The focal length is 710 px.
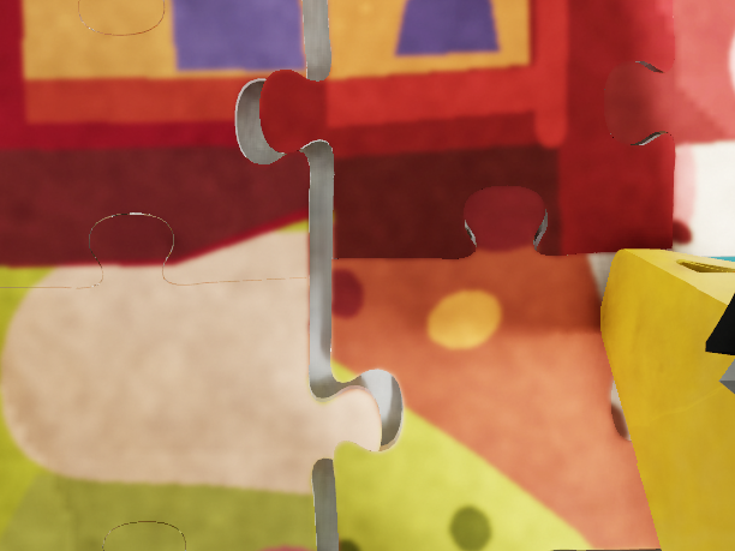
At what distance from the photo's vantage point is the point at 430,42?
0.102 metres

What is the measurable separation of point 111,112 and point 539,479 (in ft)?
0.275

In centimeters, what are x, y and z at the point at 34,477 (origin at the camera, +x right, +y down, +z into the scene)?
(-4.9, 3.0, 10.6)

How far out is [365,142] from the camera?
10.3cm

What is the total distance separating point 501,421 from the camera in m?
0.109

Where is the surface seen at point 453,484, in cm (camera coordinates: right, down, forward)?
(1.3, 3.1, 11.0)

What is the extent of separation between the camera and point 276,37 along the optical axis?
100mm

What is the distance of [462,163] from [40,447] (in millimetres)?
75

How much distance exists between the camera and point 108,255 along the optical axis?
0.338 ft

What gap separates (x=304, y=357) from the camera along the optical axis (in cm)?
10.6

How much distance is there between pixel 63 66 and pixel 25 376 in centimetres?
4.6

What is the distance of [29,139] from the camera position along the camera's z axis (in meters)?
0.100

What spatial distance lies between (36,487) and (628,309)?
8.9 cm

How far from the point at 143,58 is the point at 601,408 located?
85 millimetres

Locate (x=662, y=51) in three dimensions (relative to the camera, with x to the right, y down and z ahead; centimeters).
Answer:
(4.3, -3.3, 10.4)

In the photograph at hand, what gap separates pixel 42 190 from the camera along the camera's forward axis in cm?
10.1

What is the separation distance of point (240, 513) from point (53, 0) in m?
0.080

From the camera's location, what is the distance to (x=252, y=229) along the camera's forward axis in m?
0.104
